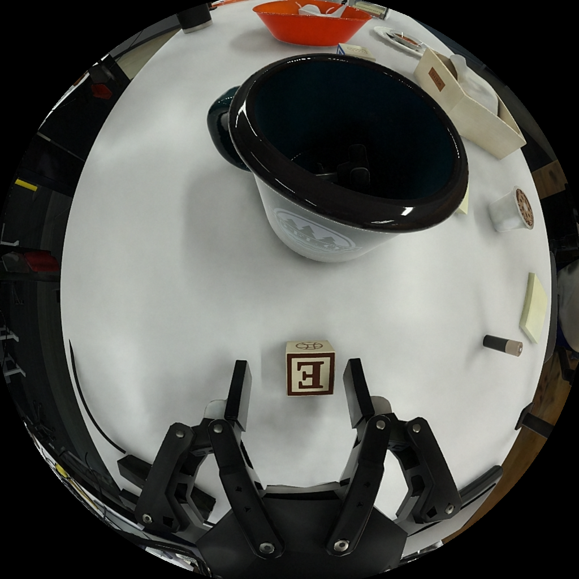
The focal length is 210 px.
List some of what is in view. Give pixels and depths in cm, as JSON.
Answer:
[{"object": "dark mug", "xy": [297, 92], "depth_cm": 7.2}, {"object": "wooden block", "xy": [303, 364], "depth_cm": 11.4}, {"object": "small white cup", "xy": [505, 217], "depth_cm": 11.8}]

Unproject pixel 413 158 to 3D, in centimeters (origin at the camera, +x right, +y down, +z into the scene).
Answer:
(7.0, -7.5, 8.5)

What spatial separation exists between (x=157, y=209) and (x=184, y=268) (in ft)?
0.213

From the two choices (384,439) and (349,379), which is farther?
(349,379)

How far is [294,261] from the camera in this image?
0.145 meters

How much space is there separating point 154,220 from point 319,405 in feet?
0.683

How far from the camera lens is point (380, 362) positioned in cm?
14.4

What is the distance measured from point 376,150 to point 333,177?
43 millimetres

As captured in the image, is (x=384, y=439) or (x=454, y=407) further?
(x=454, y=407)

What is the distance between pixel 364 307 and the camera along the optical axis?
0.473ft

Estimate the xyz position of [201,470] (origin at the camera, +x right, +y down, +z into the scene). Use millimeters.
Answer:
(-94, 194, 145)

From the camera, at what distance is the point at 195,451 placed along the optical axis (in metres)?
0.068

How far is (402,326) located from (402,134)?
135 millimetres

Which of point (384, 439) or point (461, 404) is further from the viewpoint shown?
point (461, 404)

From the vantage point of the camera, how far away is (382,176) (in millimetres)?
123

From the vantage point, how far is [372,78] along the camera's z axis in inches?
2.35

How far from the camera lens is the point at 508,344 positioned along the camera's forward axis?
0.350ft

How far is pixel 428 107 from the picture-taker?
54 mm
